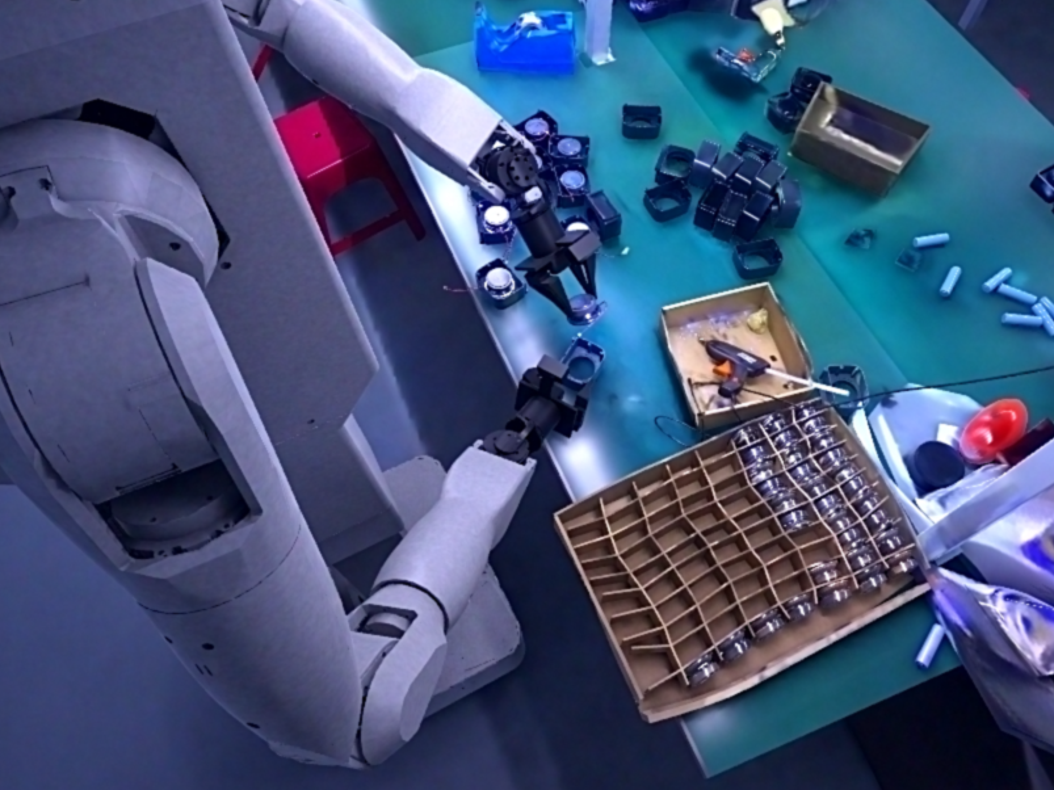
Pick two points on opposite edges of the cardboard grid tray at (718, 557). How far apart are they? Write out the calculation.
True size ~ 49.2 cm
Opposite edges: (600, 621), (891, 488)
Apparent size = sqrt((891 - 600)**2 + (621 - 488)**2) = 320 px
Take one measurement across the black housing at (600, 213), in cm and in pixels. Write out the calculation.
True size ~ 9.3 cm
Opposite edges: (586, 194), (617, 236)
Apparent size = sqrt((617 - 586)**2 + (236 - 194)**2) = 52 px
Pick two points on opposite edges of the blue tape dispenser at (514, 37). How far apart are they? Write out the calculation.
True size ~ 20.8 cm
Opposite edges: (473, 36), (575, 40)
Apparent size = sqrt((575 - 473)**2 + (40 - 36)**2) = 102 px
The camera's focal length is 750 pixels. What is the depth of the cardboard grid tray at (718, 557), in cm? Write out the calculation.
Distance from the camera = focal length * true size / apparent size = 750 * 49.2 / 320 = 115.3 cm
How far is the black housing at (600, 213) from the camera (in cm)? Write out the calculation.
Distance from the camera = focal length * true size / apparent size = 750 * 9.3 / 52 = 134.1 cm
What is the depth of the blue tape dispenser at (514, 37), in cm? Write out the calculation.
Distance from the camera = focal length * true size / apparent size = 750 * 20.8 / 102 = 152.9 cm
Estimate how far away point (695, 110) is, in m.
1.567
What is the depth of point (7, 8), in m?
0.382
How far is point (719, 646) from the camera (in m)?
1.032
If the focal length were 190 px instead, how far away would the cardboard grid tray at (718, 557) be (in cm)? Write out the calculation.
Distance from the camera = focal length * true size / apparent size = 190 * 49.2 / 320 = 29.2 cm
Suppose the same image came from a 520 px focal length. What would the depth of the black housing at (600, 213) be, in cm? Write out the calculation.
Distance from the camera = focal length * true size / apparent size = 520 * 9.3 / 52 = 93.0 cm
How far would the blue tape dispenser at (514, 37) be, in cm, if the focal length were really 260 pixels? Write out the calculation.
Distance from the camera = focal length * true size / apparent size = 260 * 20.8 / 102 = 53.0 cm
